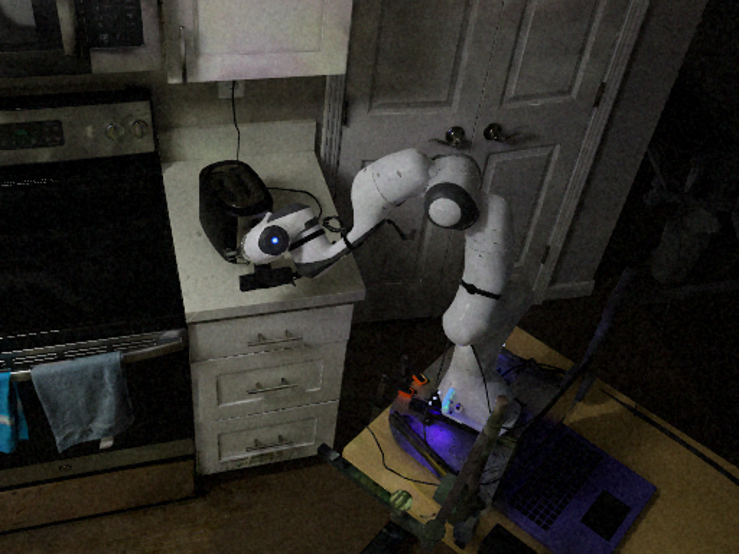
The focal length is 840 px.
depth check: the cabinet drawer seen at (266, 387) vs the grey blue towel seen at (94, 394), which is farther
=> The cabinet drawer.
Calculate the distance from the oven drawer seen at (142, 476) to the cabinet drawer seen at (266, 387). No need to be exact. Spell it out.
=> Fifty centimetres.
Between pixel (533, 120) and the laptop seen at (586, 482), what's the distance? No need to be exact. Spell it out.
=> One hundred thirty-one centimetres.
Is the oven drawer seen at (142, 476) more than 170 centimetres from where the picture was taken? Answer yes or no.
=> Yes.
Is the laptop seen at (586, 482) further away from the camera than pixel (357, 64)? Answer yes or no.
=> No.
